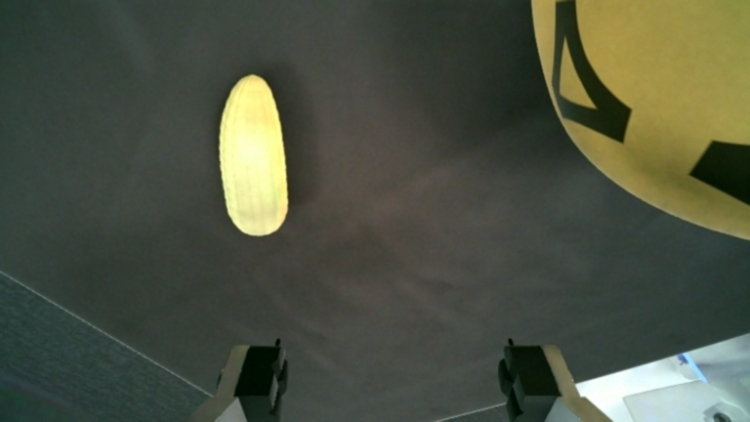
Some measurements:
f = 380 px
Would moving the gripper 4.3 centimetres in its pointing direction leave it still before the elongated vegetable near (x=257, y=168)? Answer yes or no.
yes
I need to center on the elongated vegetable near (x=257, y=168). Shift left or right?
left
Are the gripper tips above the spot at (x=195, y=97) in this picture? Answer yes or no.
no
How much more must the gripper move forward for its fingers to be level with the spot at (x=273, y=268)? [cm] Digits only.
12.3
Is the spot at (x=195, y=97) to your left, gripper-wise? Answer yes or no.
yes
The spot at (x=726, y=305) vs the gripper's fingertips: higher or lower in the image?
higher
